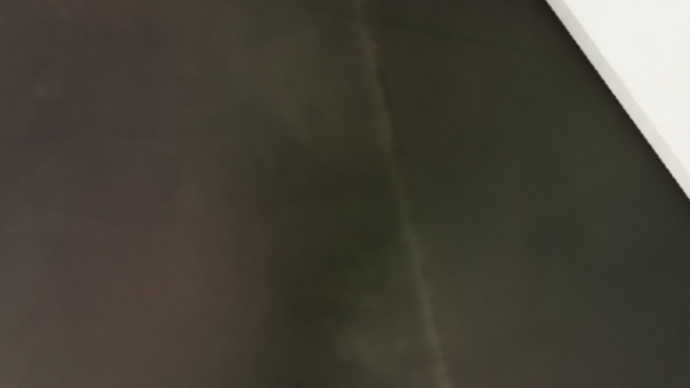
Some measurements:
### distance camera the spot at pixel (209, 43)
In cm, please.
Approx. 13.4 cm.

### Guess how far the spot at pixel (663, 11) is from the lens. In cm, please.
Approx. 13.9 cm.

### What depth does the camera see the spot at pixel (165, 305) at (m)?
Approx. 0.134 m.

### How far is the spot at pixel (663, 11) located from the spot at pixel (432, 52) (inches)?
Approx. 2.7 in.

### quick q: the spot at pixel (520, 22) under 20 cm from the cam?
Yep.

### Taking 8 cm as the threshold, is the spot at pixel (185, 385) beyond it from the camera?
Yep.

